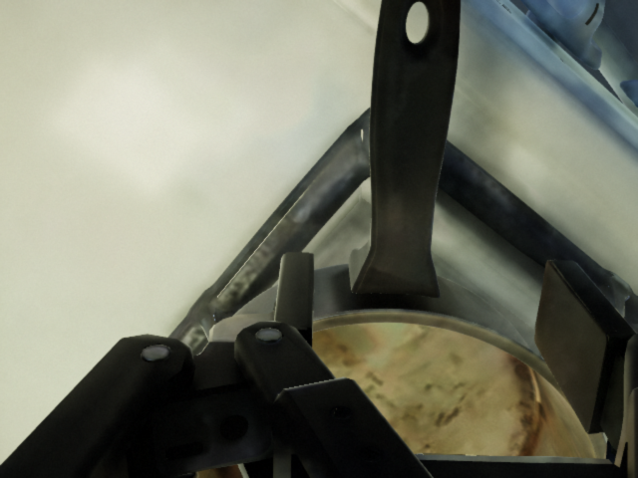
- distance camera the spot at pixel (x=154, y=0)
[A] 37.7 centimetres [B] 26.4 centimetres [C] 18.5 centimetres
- B
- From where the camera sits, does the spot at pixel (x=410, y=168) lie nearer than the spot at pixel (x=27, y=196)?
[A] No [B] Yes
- B
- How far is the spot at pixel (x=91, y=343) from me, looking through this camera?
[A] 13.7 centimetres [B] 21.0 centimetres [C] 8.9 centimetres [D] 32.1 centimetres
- D
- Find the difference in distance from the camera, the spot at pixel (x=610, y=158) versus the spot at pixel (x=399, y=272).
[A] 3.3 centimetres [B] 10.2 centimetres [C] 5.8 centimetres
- C
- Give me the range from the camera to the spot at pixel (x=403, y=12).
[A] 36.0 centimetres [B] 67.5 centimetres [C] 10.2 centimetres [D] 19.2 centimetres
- D
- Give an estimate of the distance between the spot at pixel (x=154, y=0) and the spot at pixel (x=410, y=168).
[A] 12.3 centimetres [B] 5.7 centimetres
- A
